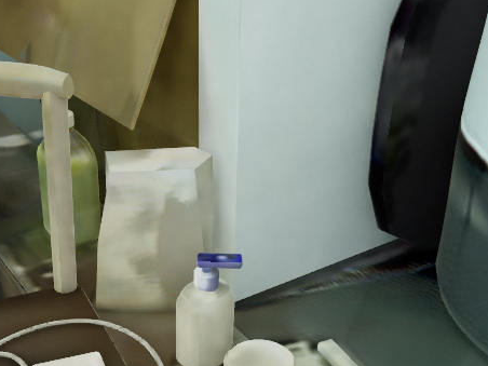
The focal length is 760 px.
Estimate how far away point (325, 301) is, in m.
1.105
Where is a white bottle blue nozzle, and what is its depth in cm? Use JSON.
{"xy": [195, 340], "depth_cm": 91.5}
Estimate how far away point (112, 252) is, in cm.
100.2
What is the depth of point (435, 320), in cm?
108.8
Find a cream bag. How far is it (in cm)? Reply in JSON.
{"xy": [160, 257], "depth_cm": 101.0}
